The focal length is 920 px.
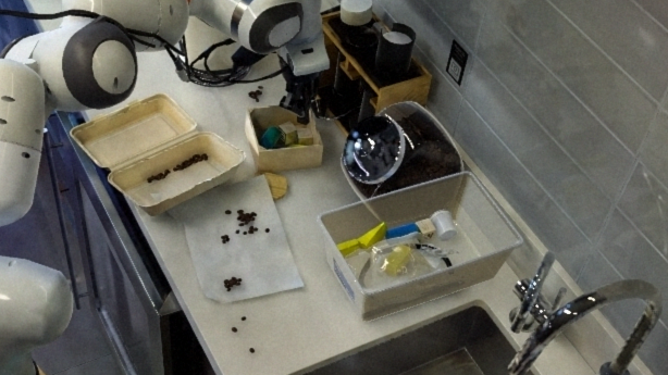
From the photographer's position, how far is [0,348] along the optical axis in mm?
1132

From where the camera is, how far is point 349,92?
1972mm

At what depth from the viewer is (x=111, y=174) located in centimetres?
176.1

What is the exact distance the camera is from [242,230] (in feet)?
5.710

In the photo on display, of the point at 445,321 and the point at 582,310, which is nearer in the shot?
the point at 582,310

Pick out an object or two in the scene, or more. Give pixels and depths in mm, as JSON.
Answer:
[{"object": "translucent plastic bin", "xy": [477, 252], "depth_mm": 1758}, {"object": "white paper towel sheet", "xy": [242, 257], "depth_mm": 1696}, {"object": "black cylinder", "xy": [392, 63], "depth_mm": 1765}, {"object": "tall faucet spout", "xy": [592, 299], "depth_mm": 1227}, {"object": "takeout clamshell container", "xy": [130, 134], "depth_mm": 1886}]

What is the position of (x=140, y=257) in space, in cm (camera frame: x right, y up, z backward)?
(-36.4, -13.2, -174.0)

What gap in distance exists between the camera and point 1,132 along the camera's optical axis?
1.131 m

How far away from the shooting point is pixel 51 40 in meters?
1.208

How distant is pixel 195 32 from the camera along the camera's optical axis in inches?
75.77

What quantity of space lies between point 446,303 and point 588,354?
26.3 centimetres

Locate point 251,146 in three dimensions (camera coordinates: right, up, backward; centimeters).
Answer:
(-16.6, 8.3, -187.4)

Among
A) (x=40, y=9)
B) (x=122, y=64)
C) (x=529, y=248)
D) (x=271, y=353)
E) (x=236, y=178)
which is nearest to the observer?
(x=122, y=64)

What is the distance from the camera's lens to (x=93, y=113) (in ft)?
6.316

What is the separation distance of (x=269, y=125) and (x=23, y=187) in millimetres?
833

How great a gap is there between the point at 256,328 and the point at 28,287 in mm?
546

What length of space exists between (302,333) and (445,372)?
0.332 meters
